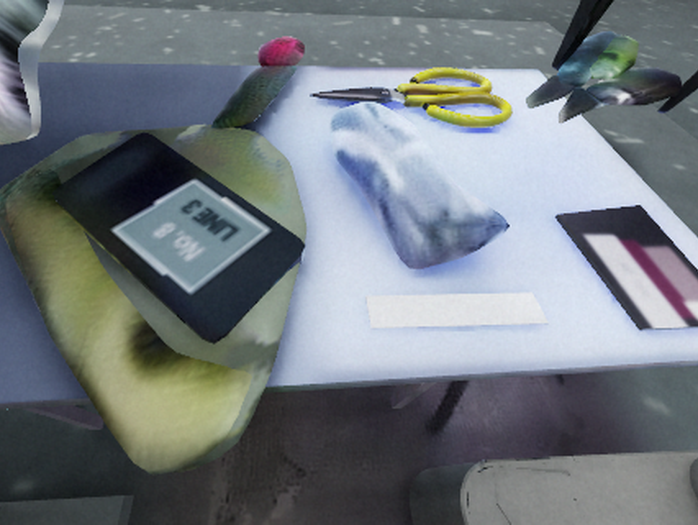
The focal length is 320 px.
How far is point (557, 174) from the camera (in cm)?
26.2
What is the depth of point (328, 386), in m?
0.16
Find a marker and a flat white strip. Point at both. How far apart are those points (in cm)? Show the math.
Marker: at (276, 58), depth ~ 31.1 cm
Flat white strip: at (503, 310), depth ~ 18.3 cm
Difference across the image ~ 26.9 cm
Depth difference = 31.1 - 18.3 = 12.8 cm
Distance = sqrt(difference across the image**2 + depth difference**2) = sqrt(26.9**2 + 12.8**2) = 29.8 cm
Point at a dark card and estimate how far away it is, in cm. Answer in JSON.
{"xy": [633, 235], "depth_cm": 22.0}
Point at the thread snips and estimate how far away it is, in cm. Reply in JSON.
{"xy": [621, 79], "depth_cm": 17.1}
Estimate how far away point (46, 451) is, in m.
0.56
